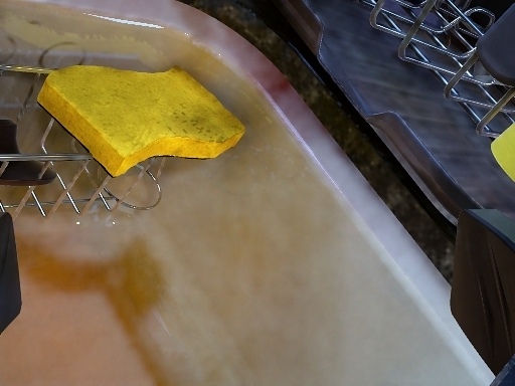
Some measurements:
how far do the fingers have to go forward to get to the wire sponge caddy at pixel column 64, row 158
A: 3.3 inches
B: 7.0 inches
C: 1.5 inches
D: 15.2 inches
B
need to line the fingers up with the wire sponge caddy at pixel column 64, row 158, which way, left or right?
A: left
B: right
A
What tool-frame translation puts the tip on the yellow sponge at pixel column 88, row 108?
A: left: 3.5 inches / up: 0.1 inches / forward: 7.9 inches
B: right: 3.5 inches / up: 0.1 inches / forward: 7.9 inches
A
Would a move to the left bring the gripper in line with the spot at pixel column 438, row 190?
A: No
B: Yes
A
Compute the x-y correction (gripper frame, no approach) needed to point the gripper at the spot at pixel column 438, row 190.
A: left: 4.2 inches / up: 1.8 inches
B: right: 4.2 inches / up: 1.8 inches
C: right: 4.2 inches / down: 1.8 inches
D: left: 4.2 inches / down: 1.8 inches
C
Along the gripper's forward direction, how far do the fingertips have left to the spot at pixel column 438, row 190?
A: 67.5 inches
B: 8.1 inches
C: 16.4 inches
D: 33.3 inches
B
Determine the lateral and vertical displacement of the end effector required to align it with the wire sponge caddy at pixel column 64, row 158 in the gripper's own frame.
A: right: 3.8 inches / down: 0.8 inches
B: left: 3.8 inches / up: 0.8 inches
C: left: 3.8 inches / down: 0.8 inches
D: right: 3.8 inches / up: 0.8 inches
C
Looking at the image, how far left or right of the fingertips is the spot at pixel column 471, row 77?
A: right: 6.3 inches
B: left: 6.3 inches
A
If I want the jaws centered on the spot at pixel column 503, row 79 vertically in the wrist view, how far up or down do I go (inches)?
Up: 0.7 inches
